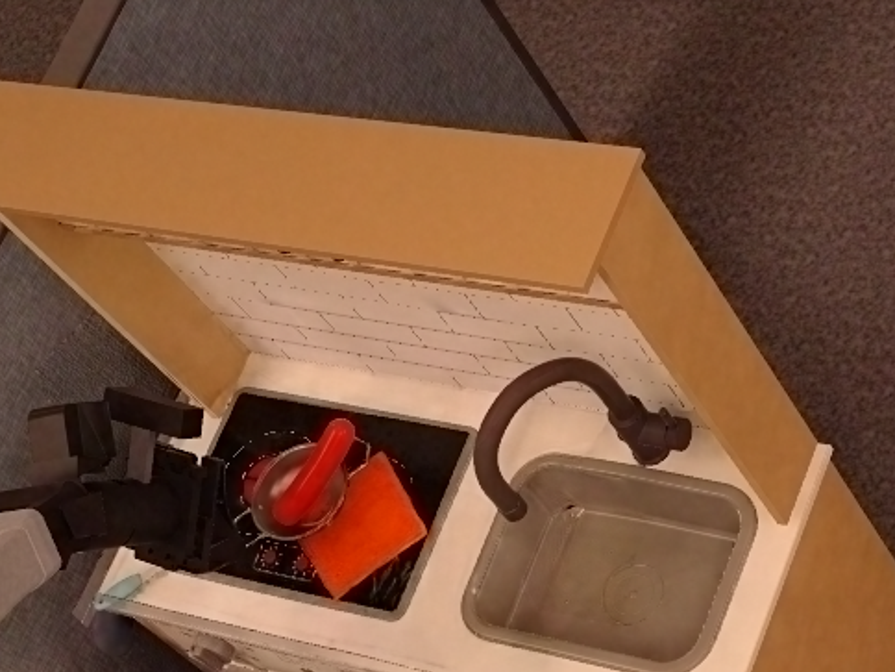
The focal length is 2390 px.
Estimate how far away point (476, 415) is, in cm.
216.1
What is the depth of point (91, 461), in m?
1.947
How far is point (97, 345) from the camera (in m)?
2.292
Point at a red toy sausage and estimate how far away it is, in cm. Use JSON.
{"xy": [293, 504], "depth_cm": 214.0}
